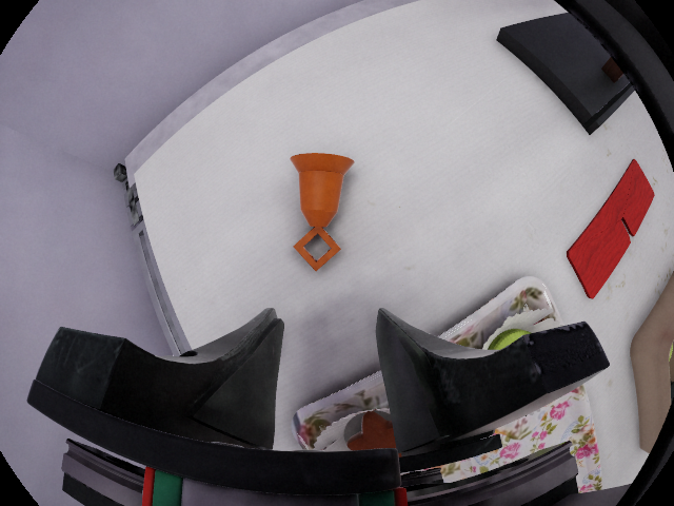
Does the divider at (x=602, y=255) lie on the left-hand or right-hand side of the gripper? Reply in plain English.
Hmm, right.

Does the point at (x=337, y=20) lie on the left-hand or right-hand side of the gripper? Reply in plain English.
Hmm, right.

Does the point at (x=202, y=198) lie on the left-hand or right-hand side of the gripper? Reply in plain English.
Hmm, left.

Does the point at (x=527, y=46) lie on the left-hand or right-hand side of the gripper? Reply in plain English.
Hmm, right.

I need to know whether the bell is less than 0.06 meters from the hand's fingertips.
No

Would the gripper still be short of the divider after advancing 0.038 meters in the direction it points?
No

